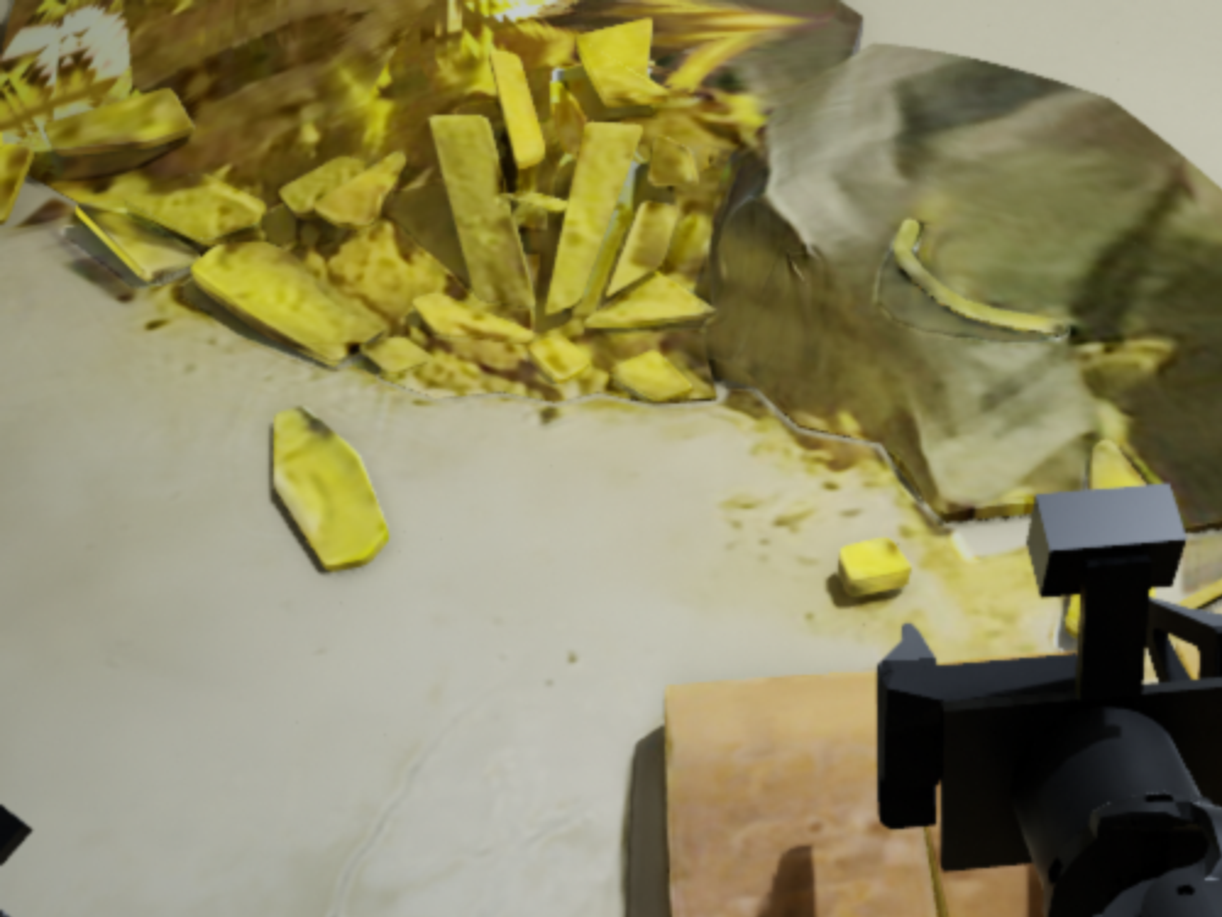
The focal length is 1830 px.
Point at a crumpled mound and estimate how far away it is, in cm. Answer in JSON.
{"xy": [978, 231], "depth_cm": 91.9}
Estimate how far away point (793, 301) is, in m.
0.910
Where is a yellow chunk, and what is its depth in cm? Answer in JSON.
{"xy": [314, 475], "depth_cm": 89.9}
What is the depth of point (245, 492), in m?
0.901
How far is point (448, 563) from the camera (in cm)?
87.5
